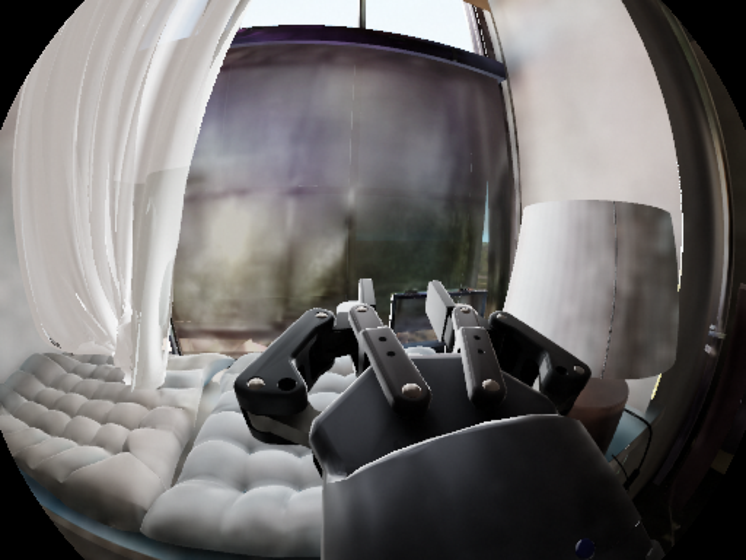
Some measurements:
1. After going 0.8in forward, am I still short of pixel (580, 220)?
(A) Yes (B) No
(A) Yes
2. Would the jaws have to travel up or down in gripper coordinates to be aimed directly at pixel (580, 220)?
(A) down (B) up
(B) up
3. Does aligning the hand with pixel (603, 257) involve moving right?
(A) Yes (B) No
(A) Yes
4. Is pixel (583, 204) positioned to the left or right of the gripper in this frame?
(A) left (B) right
(B) right
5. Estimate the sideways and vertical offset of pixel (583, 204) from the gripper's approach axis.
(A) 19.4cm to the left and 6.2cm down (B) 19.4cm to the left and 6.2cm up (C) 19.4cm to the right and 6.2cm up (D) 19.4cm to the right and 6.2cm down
(C) 19.4cm to the right and 6.2cm up
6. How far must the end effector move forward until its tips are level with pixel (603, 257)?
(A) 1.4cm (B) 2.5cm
(A) 1.4cm
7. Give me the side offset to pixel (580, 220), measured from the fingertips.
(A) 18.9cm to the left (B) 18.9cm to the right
(B) 18.9cm to the right
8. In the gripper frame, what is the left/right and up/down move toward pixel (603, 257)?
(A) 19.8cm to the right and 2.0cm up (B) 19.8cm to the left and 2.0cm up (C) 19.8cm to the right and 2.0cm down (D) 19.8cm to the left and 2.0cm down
(A) 19.8cm to the right and 2.0cm up
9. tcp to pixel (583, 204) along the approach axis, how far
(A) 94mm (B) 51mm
(B) 51mm
